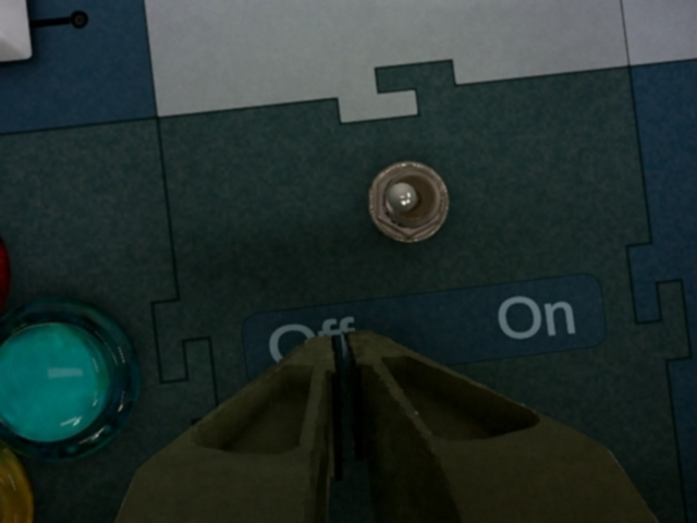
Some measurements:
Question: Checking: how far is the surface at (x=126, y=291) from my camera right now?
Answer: 15.7 cm

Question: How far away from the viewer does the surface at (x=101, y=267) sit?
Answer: 15.7 cm

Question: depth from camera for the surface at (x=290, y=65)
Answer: 15.9 cm

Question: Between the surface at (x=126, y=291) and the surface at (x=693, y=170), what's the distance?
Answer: 12.2 cm

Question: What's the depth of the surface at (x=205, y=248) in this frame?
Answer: 15.8 cm

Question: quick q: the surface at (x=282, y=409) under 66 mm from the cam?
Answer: nope

